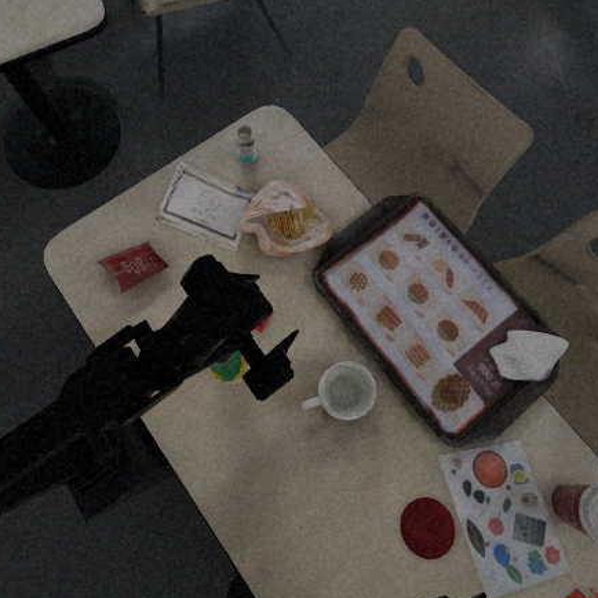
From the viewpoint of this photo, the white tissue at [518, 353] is 100.0 centimeters away.
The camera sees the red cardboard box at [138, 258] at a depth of 99.9 centimeters.
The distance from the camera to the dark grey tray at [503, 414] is 99.1 centimeters.
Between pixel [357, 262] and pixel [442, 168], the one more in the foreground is pixel [357, 262].
